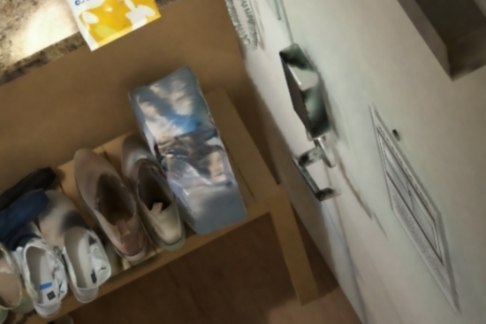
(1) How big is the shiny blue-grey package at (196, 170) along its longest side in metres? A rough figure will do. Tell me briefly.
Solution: Roughly 0.3 m.
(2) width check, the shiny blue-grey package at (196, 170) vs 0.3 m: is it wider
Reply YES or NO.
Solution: NO
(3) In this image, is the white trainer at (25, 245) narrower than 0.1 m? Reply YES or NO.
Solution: YES
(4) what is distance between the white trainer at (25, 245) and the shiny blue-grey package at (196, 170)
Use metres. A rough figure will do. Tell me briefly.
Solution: It's about 0.4 m.
